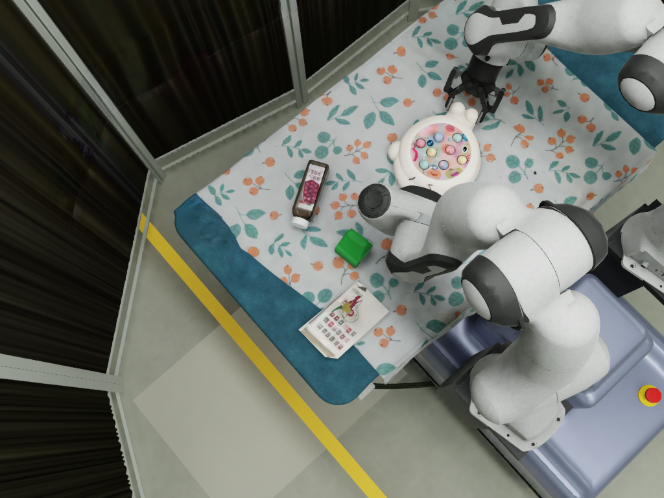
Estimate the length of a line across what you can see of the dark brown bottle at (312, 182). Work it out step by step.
Actual size ≈ 14.5 cm
Endpoints: (301, 217), (320, 162)
Size in pixels = √((320 − 301)² + (217 − 162)²) = 58 px
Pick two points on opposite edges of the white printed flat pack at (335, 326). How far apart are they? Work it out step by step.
Actual size ≈ 18.2 cm
Endpoints: (315, 346), (372, 294)
Size in pixels = √((372 − 315)² + (346 − 294)²) = 77 px
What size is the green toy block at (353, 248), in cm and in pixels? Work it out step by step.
Actual size ≈ 6.9 cm
Endpoints: (341, 239), (364, 257)
Size in pixels = √((364 − 341)² + (257 − 239)²) = 29 px
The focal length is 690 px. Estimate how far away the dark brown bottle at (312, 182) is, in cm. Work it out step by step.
Depth = focal length × actual size ÷ size in pixels = 690 × 14.5 ÷ 58 = 172.5 cm
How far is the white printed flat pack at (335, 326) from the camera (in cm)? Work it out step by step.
Depth = focal length × actual size ÷ size in pixels = 690 × 18.2 ÷ 77 = 163.1 cm
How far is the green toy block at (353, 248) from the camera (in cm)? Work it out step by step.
Depth = focal length × actual size ÷ size in pixels = 690 × 6.9 ÷ 29 = 164.2 cm
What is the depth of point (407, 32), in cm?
179.7
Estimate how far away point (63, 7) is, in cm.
153.0
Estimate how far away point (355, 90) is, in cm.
176.1
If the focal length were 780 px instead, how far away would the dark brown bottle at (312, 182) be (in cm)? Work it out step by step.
Depth = focal length × actual size ÷ size in pixels = 780 × 14.5 ÷ 58 = 195.0 cm
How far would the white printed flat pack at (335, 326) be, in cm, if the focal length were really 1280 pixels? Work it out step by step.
Depth = focal length × actual size ÷ size in pixels = 1280 × 18.2 ÷ 77 = 302.5 cm
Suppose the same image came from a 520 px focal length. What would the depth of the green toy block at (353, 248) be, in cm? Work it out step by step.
Depth = focal length × actual size ÷ size in pixels = 520 × 6.9 ÷ 29 = 123.7 cm
